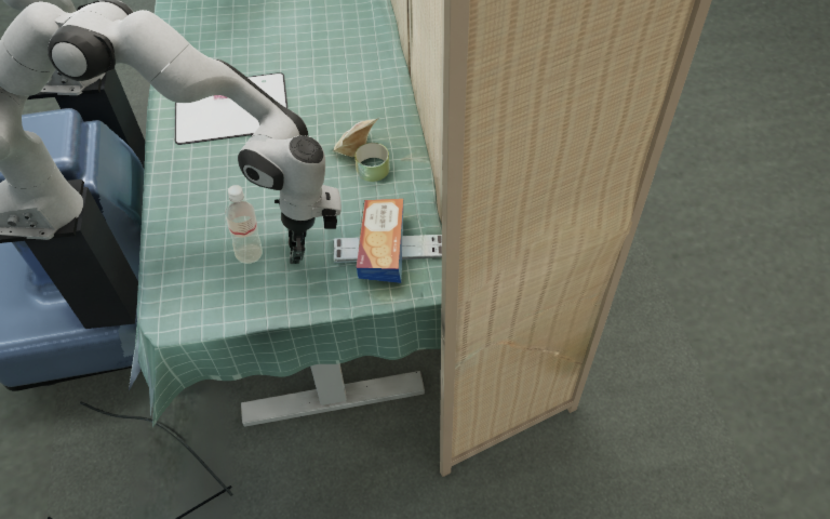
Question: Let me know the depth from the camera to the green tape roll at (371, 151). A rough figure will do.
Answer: About 2.0 metres.

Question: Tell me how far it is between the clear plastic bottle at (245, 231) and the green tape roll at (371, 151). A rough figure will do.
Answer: About 0.4 metres.

